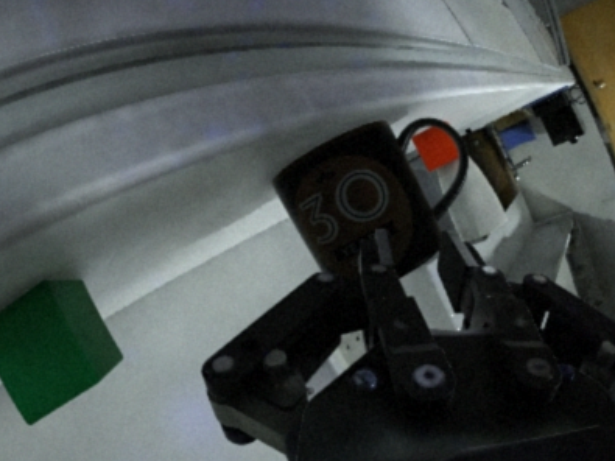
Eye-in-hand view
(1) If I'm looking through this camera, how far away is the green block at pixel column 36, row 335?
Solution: 4.8in
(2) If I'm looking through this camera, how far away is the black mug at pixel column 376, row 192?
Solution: 7.9in
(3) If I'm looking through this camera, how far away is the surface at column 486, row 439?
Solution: 2.2in
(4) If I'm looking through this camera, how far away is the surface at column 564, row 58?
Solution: 41.0in
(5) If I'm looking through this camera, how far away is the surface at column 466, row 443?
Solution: 2.2in
